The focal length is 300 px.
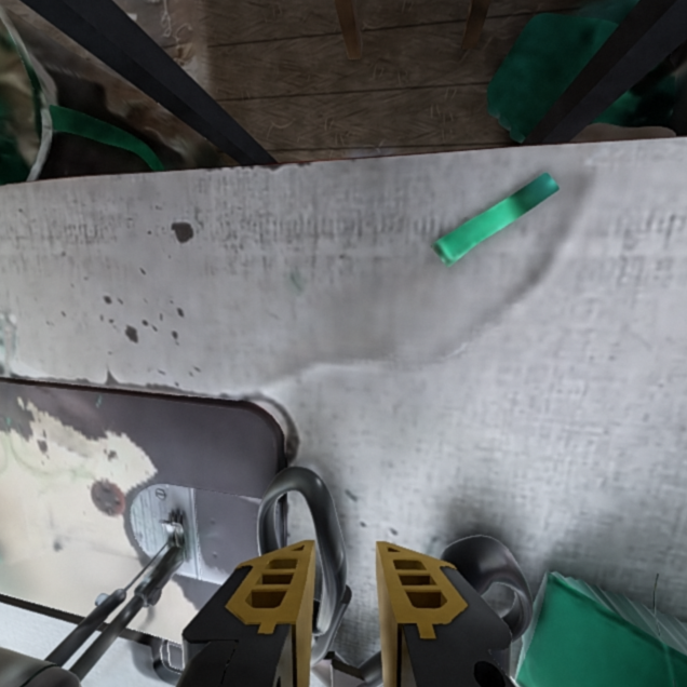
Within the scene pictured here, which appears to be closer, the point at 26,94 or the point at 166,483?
the point at 166,483

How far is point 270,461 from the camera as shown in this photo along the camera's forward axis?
0.16 meters

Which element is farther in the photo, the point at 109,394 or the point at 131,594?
the point at 131,594

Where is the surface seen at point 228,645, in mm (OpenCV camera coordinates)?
(-25, 66, 65)

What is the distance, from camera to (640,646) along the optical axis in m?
0.11

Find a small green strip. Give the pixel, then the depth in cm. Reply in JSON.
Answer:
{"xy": [476, 228], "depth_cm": 11.4}

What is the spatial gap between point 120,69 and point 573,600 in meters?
0.63

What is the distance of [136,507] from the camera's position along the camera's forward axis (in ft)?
0.59

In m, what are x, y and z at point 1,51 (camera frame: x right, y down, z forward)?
(-0.477, -0.408, 0.414)

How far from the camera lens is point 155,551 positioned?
18.4 centimetres

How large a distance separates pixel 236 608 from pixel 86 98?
728 mm

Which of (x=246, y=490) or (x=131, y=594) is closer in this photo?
(x=246, y=490)

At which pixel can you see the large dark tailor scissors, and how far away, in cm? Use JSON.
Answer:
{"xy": [326, 520], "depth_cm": 13.5}

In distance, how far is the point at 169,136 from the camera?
24.91 inches

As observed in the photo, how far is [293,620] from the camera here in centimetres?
7.3

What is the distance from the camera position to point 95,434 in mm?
177

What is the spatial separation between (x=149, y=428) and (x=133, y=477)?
0.04 meters

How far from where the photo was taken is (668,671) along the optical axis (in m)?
0.11

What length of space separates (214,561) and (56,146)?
59.5 cm
